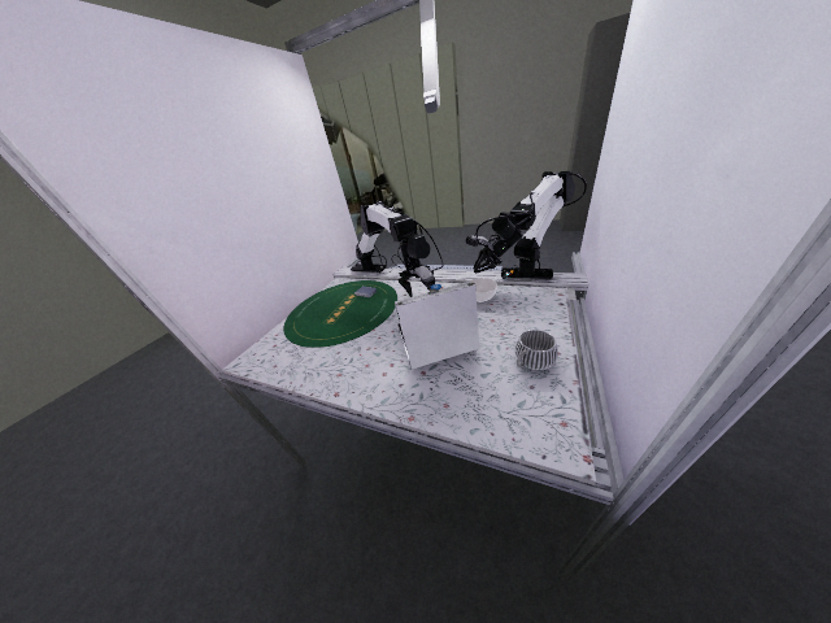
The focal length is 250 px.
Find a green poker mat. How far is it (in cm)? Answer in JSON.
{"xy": [312, 327], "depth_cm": 101.7}
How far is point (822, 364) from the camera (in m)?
1.33
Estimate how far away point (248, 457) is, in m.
1.43
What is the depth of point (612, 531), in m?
0.53
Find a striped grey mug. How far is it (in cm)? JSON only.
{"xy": [527, 351], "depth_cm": 64.5}
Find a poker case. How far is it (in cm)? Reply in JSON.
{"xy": [440, 316], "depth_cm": 64.5}
